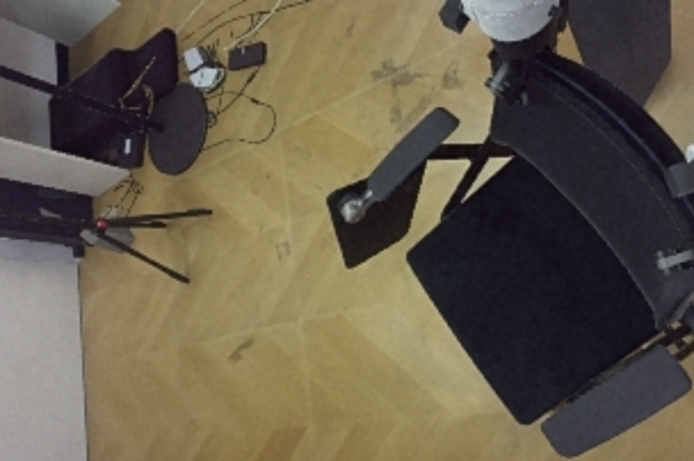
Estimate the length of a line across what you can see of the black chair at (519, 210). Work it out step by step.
Actual span ~ 63.2 cm
Edges: (421, 121), (684, 359)
Span in the image = sqrt((684 - 421)**2 + (359 - 121)**2) = 355 px
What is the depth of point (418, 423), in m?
1.592
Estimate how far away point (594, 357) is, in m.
0.883
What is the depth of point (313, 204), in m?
1.874
